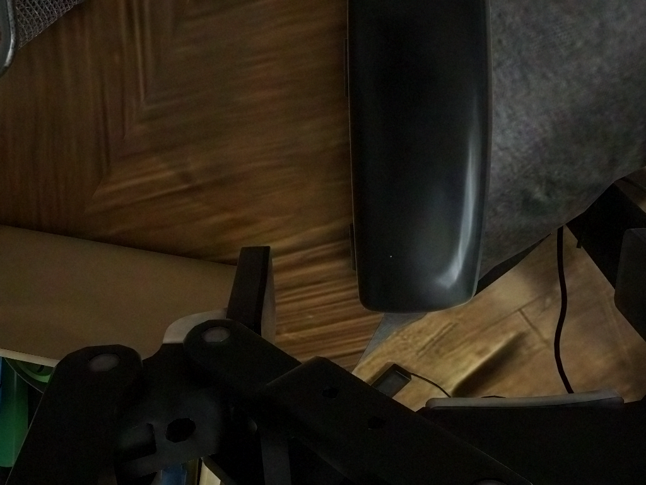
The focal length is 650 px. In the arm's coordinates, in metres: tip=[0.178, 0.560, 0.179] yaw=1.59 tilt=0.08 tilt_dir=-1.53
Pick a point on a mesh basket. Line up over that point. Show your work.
Mesh basket: at (10, 21)
Going straight down, the gripper lands at: (406, 133)
Gap right in the picture: about -0.125 m
Gap up in the picture: about 0.057 m
Picture right, in the arm's axes = (cos(yaw), sin(yaw)) = (cos(1.59), sin(1.59)) = (-0.019, 1.000)
Picture up, in the arm's axes = (-sin(yaw), cos(yaw)) = (-1.000, -0.019)
Move = gap right * picture right + gap up * picture up = -0.125 * (-0.019, 1.000) + 0.057 * (-1.000, -0.019) = (-0.055, -0.126) m
New position = tip + move = (0.178, 0.560) + (-0.055, -0.126) = (0.123, 0.434) m
Length of the move = sqrt((-0.055)^2 + (-0.126)^2) = 0.137 m
Lined up to begin with (within 0.02 m)? 0.137 >= 0.02, so no
